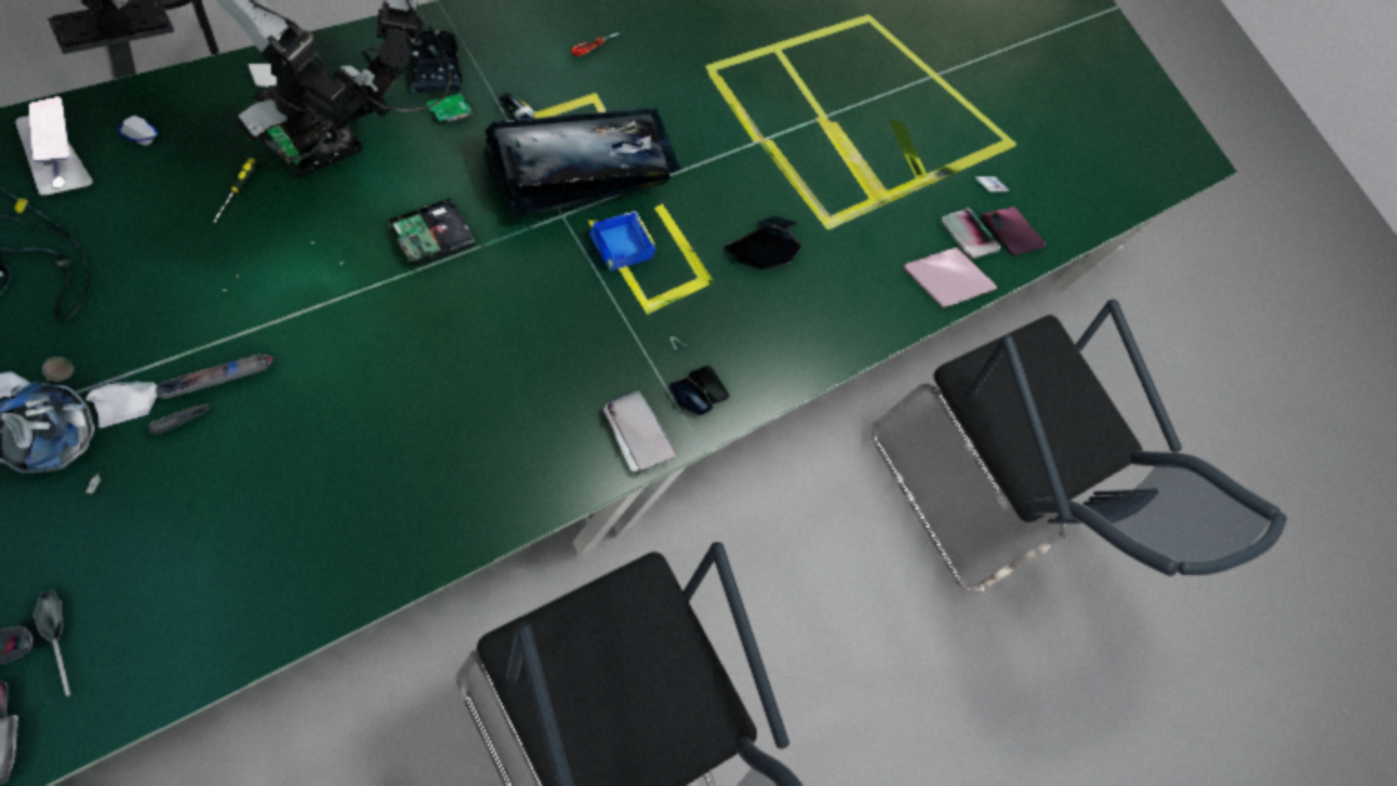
<question>In the real world, how wide is the hard drive at (444, 233)? Use meters. Number only.</question>
<answer>0.14</answer>
<question>the depth at the blue square container? Use meters. Number only.</question>
<answer>2.36</answer>
<question>Work out how long the black tray at (541, 150) is. Use meters. Number only.</question>
<answer>0.39</answer>
<question>I want to know how far the hard drive at (444, 233) is from the camera. Use meters. Number only.</question>
<answer>2.21</answer>
